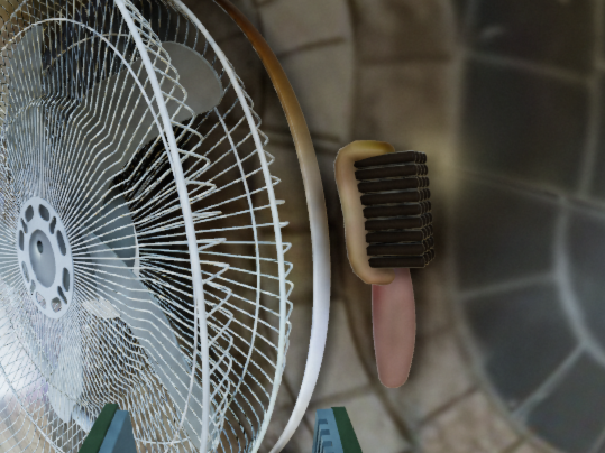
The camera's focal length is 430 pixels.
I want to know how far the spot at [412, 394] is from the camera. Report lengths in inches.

About 8.6 in from the camera.

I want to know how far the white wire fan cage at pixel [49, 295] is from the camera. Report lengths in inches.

About 10.8 in from the camera.

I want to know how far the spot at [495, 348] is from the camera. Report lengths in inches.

About 7.6 in from the camera.

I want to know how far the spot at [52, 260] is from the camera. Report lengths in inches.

About 10.6 in from the camera.

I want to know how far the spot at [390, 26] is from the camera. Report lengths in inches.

About 7.9 in from the camera.

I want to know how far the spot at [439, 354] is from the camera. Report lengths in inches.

About 8.2 in from the camera.

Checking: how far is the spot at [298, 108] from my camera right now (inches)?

8.8 in, roughly.

